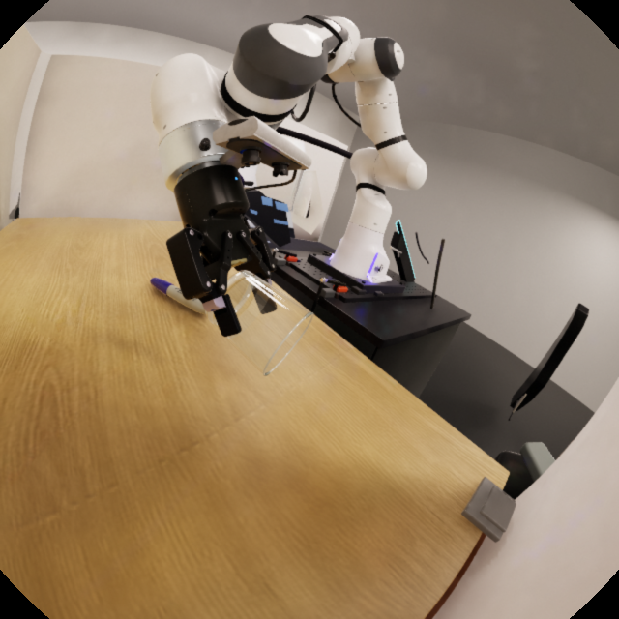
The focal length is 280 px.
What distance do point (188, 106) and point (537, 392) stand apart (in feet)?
5.74

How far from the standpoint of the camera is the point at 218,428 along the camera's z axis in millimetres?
232

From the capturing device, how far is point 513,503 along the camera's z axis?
0.19 m

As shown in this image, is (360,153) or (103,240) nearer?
(103,240)

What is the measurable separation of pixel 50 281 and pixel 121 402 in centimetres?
31.8

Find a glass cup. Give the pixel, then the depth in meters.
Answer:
(276, 315), 0.253 meters

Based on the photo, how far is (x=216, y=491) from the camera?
174 mm

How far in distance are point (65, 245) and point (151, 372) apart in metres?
0.51

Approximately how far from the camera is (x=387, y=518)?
0.19 meters

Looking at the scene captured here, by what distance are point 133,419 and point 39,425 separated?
9.6 centimetres

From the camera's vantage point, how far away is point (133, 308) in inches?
14.13

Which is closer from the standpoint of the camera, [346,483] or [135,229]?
[346,483]

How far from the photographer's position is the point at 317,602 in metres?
0.11

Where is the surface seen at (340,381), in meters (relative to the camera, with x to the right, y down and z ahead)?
(0.042, 0.096, 0.360)

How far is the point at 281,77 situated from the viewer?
203 mm

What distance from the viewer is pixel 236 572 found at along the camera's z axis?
4.72 inches

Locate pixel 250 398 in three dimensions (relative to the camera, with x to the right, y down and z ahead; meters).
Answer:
(-0.063, 0.095, 0.282)
